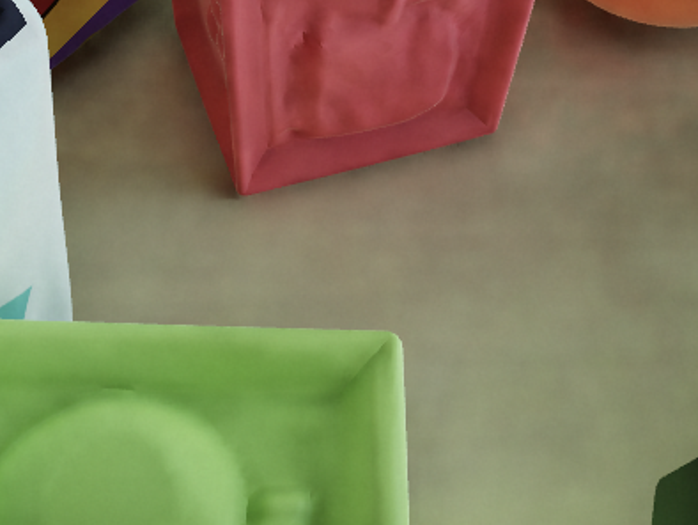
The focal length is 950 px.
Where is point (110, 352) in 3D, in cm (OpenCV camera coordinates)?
(-2.7, 1.0, 10.7)

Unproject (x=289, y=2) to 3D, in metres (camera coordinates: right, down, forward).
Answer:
(-0.010, -0.043, 0.156)

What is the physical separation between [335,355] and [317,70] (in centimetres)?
7.5

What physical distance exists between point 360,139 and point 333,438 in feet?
0.32

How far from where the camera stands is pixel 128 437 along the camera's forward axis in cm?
9.9

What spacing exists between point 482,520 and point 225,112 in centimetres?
9.4

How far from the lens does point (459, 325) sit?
172 millimetres

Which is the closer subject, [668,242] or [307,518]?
[307,518]

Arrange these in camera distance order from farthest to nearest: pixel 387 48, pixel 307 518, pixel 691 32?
pixel 691 32 > pixel 387 48 > pixel 307 518

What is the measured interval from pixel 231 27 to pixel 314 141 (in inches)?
1.60

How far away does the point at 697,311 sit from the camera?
17.6cm

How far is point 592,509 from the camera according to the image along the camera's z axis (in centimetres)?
15.3

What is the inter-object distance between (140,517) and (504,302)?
96 millimetres

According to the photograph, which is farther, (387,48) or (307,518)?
(387,48)

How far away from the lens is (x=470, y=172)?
193 mm

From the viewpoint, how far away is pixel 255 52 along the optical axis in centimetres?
16.0

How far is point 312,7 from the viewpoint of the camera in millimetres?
160

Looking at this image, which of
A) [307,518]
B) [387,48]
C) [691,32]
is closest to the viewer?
[307,518]

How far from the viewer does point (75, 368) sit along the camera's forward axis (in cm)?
10.6

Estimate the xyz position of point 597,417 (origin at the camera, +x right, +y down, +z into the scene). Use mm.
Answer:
(42, 26, 163)

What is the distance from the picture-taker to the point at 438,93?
184mm

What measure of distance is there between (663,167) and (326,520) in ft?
0.42

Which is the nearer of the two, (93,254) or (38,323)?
(38,323)
